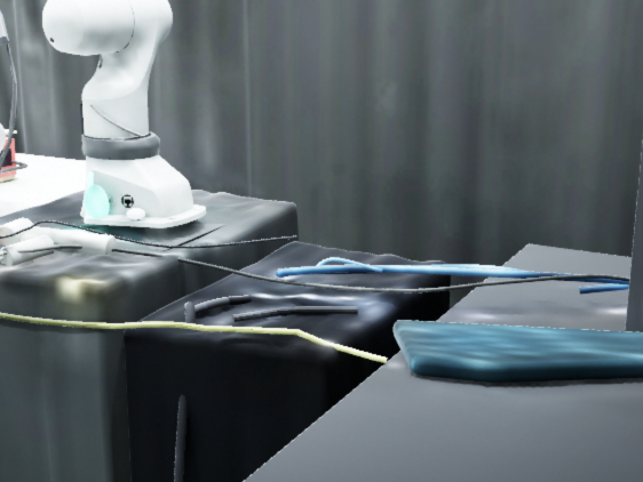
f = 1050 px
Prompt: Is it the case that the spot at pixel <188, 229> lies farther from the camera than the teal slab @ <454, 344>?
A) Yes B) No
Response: A

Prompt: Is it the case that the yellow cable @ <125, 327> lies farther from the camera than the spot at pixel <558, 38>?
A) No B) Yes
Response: A

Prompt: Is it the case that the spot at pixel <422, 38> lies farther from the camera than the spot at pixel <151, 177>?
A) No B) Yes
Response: B

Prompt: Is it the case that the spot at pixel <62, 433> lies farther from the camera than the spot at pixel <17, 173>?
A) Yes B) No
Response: B

